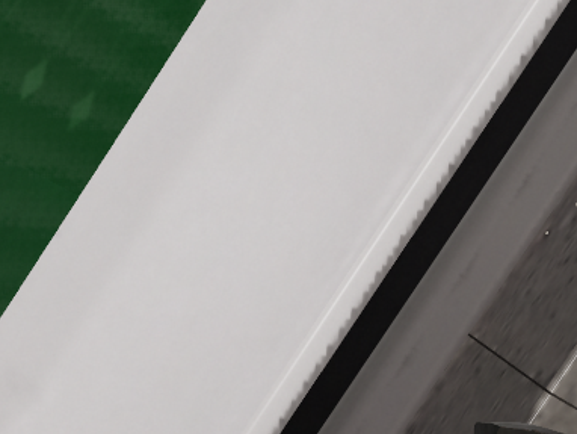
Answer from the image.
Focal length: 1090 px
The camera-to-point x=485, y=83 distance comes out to 0.420 m.
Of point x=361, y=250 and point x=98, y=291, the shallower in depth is point x=98, y=291.
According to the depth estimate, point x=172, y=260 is 0.374 m from the camera.
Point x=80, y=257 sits 0.353 m from the camera.
